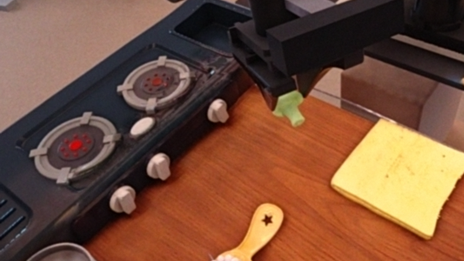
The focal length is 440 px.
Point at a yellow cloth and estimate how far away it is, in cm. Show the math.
Location: (405, 180)
Opposite edges: (355, 148), (447, 197)
Size in pixels = sqrt((447 - 355)^2 + (197 - 148)^2) = 104 px
Physical size: about 10.1 cm
Distance from the camera = focal length * physical size / size in pixels = 440 * 10.1 / 104 = 42.7 cm
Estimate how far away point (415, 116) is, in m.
0.802
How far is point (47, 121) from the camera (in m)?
0.484
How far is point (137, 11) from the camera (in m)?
2.030
